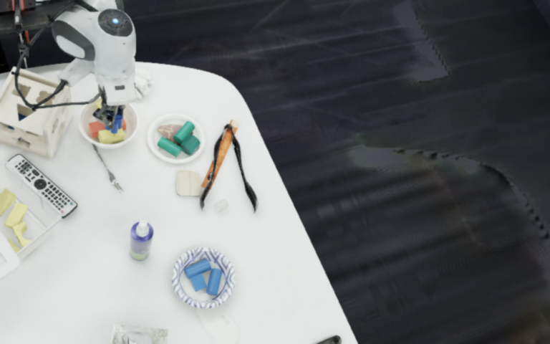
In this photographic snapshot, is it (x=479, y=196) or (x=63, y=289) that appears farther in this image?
(x=479, y=196)

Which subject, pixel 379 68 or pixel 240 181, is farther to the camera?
pixel 379 68

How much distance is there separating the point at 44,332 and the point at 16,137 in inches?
18.56

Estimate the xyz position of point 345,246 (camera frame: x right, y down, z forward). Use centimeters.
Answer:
(27.7, 29.4, 255.3)

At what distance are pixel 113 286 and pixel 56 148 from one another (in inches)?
15.38

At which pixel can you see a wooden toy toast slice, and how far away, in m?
(183,184), 1.681 m

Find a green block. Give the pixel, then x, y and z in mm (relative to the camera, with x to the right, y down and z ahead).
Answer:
(187, 147), at (-227, -64, 1694)

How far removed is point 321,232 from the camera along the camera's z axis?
2.558 metres

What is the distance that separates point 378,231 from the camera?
2616mm

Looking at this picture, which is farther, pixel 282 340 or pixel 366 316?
pixel 366 316

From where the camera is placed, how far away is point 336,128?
2.792 m

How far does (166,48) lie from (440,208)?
1343 mm

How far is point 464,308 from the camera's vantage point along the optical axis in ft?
8.374

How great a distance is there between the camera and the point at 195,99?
1812 millimetres

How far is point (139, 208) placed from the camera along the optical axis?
1632mm

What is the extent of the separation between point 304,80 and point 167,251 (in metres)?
1.456

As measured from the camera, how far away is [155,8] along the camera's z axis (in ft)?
9.369

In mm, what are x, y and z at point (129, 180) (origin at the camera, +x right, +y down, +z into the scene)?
(-370, 21, 1661)

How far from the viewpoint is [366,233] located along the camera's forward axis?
8.529ft
